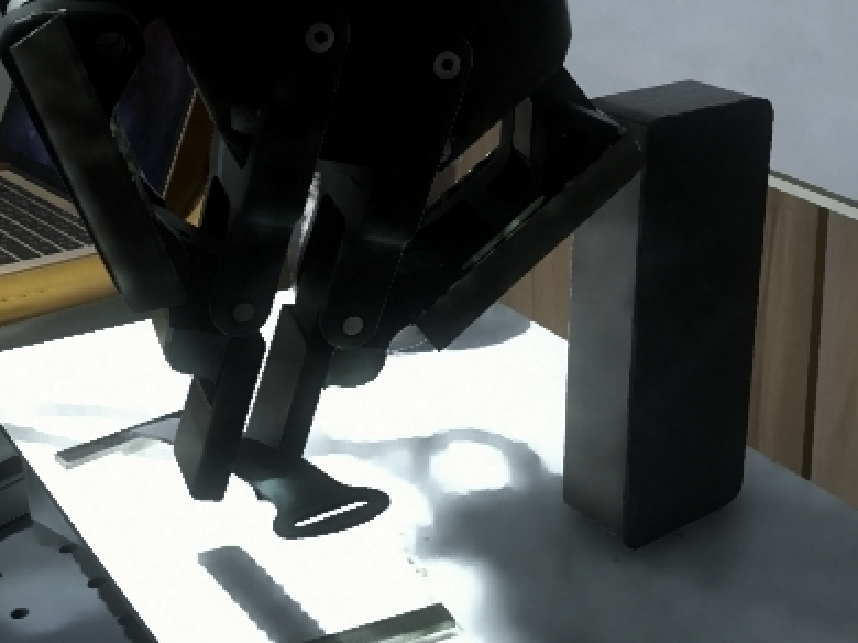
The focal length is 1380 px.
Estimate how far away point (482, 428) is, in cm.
46.1
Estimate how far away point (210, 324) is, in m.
0.270
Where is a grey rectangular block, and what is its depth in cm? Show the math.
Position in the image: (632, 450)
Edge pixels: (642, 547), (681, 81)
Apparent size = sqrt((681 - 642)^2 + (547 - 81)^2) = 468 px
True size ≈ 13.3 cm
Distance = focal length * true size / apparent size = 1380 * 13.3 / 468 = 39.2 cm
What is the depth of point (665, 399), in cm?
38.4
